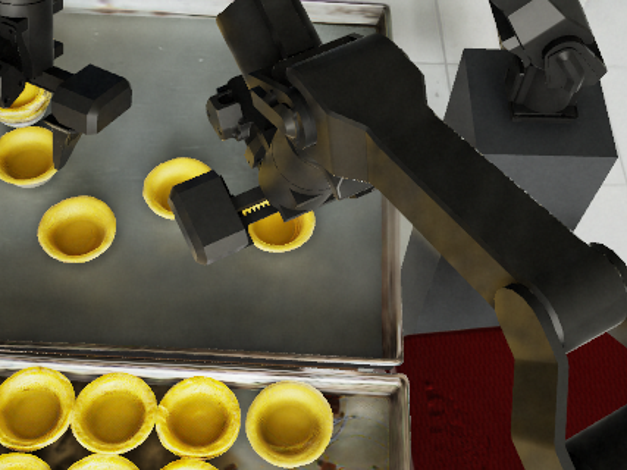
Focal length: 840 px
the yellow tart shell near (15, 166) depth from viewpoint - 77.0 cm
the spot at pixel (546, 453) z distance from camera - 35.1 cm
nearer the camera, the spot at pixel (488, 94) or the spot at pixel (514, 199) - the spot at pixel (514, 199)
